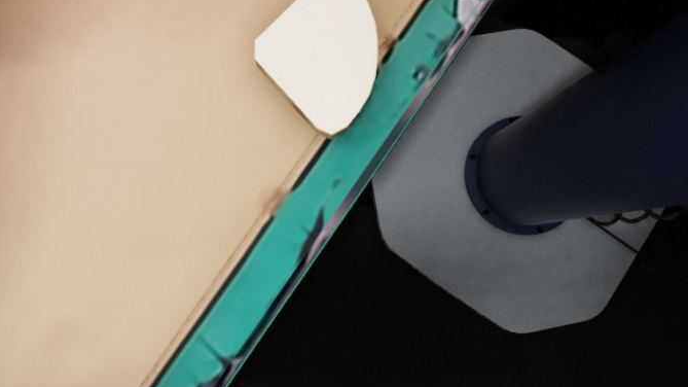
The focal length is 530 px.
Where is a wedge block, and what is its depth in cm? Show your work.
Position in the image: (306, 62)
Opposite edges: (285, 99), (373, 15)
Apparent size = √((373 − 285)² + (99 − 15)²) = 122 px
Actual size ≈ 4.7 cm
Depth = focal length × actual size / apparent size = 530 × 4.7 / 122 = 20.4 cm
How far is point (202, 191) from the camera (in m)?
0.205
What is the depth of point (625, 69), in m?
0.506
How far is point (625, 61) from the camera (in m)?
0.516
